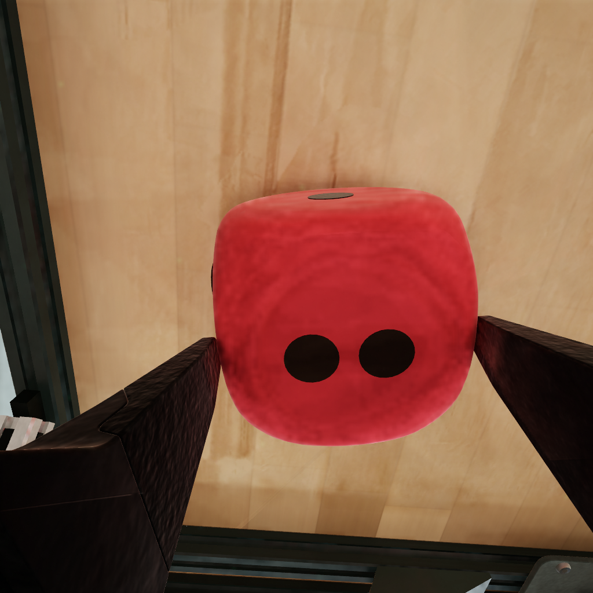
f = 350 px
Question: Under 16 cm from my fingertips to the point at [381, 23]?
Answer: yes

Question: Test item: indicate whether the point at [416, 544] is located left or right of the gripper.
Answer: right

Question: Tell me how to nudge the arm so it's aiming right at the point at [174, 89]. [cm]
Answer: 6.5 cm left, 8.0 cm up

Question: How far away does the point at [174, 89] sit from the point where this was shot (cm)?
Answer: around 14.6 cm

